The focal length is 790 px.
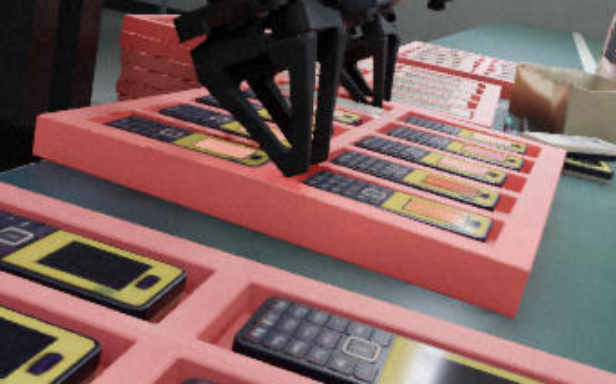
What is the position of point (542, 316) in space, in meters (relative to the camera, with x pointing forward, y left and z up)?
(0.442, -0.126, -0.068)

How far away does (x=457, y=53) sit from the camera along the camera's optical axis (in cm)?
163.9

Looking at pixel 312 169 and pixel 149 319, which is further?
pixel 312 169

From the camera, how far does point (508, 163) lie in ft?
2.208

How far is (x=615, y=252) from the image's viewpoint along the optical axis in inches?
23.33

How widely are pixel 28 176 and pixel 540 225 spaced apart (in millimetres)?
321

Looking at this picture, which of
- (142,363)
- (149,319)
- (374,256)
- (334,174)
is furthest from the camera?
(334,174)

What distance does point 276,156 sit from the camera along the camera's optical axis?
17.65 inches

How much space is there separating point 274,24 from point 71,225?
0.157 meters

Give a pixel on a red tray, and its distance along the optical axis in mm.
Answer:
[307,209], 453 mm

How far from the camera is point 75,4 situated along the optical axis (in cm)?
103.1

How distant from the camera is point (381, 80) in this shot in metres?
0.802

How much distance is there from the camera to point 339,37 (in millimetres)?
467

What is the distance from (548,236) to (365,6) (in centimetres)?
31.9

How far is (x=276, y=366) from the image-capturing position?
0.272m

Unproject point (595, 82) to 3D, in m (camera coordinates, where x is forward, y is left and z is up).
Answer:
(1.164, -0.398, 0.152)

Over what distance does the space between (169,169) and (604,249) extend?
12.76 inches
